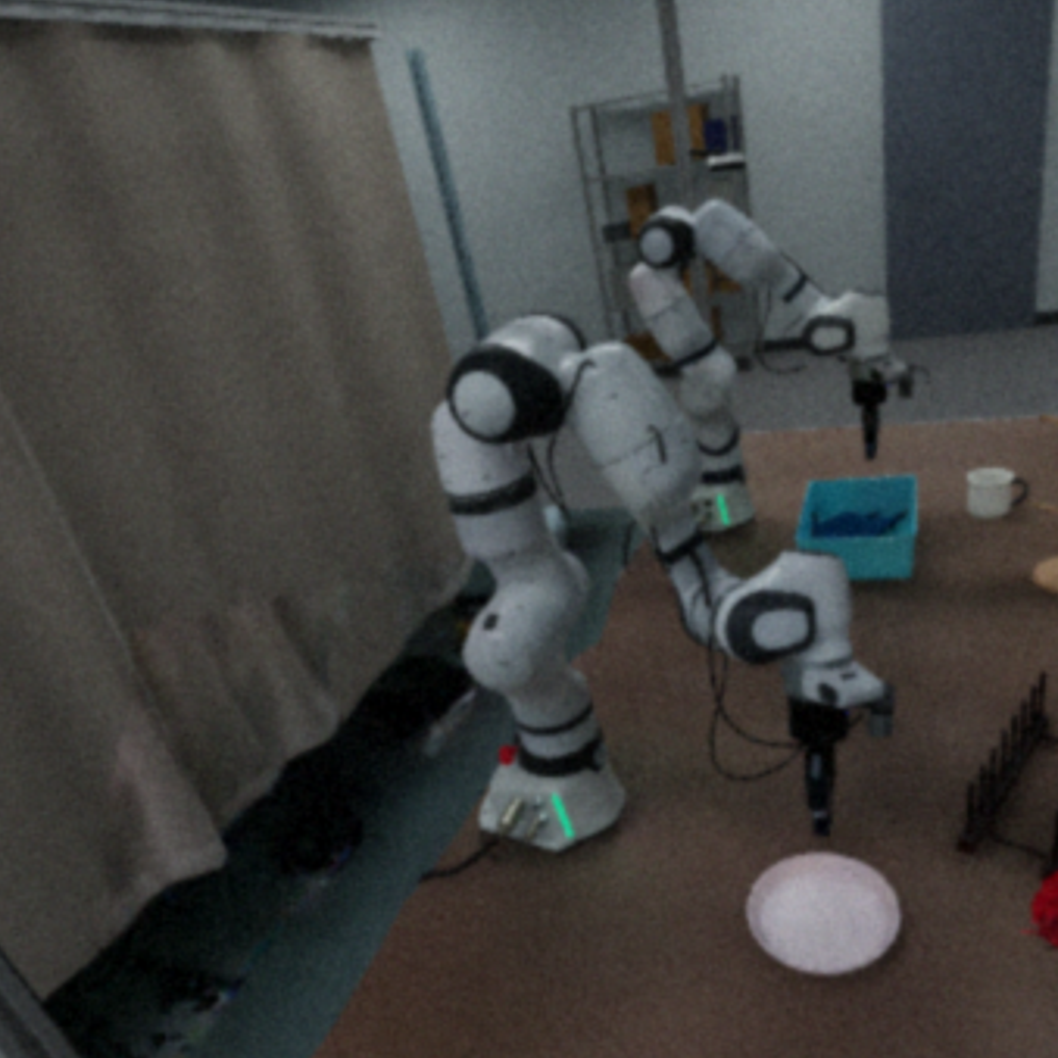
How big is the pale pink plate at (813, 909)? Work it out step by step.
Actual size ~ 18.1 cm
Edge pixels: (749, 914), (898, 914)
Size in the image = 898 - 749 = 149 px
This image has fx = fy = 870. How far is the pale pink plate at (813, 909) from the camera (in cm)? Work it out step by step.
Distance from the camera = focal length * actual size / size in the image = 870 * 18.1 / 149 = 105.7 cm
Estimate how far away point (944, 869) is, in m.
1.12
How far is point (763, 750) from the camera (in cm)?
138.3
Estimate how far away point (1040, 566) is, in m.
1.70
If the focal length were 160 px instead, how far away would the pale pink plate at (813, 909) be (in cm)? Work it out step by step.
Distance from the camera = focal length * actual size / size in the image = 160 * 18.1 / 149 = 19.4 cm
